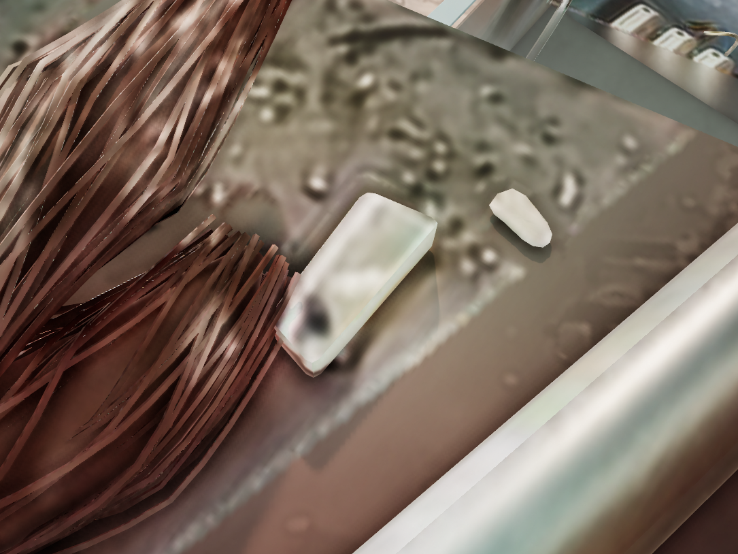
Measured from the camera, the small off-white chip at column 524, row 223 is 15.9 cm away.
From the viewpoint of this photo, pixel column 666, row 418 is 11.7 cm away.
The distance from the camera to pixel column 349, row 352 is 15.0 cm.
distance from pixel column 666, row 418 to the off-white rectangular block at column 372, row 252 is roughly 5.6 cm
The distance separating the small off-white chip at column 524, row 223 and pixel column 711, row 350 is roughly 4.7 cm.
The distance between the lens and the off-white rectangular block at column 372, row 252 is 14.7 cm.
The distance between the lens and pixel column 711, row 350 is 12.2 cm.
The depth of pixel column 158, row 18 is 12.9 cm.
